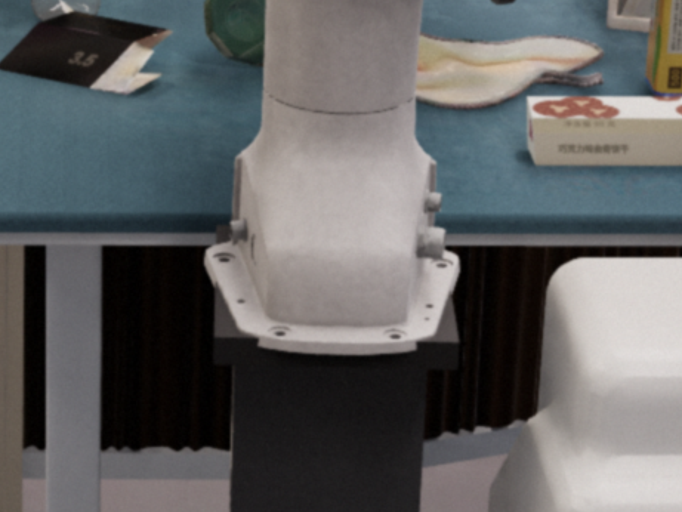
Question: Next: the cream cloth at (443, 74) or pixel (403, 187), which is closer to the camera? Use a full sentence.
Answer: Comparing how far the cream cloth at (443, 74) and pixel (403, 187) are from the camera, the nearer is pixel (403, 187).

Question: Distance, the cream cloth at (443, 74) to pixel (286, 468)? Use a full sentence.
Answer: The actual distance between the cream cloth at (443, 74) and pixel (286, 468) is close to 0.55 m.

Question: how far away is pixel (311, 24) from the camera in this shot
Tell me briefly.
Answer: The distance between the lens and pixel (311, 24) is 2.00 m.

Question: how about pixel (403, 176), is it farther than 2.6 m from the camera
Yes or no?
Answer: no

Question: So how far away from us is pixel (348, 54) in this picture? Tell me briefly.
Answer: The distance from the camera to pixel (348, 54) is 2.01 m.

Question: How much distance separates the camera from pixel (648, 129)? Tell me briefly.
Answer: The z-distance from the camera to pixel (648, 129) is 2.37 m.

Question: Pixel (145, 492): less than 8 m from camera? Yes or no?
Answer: yes

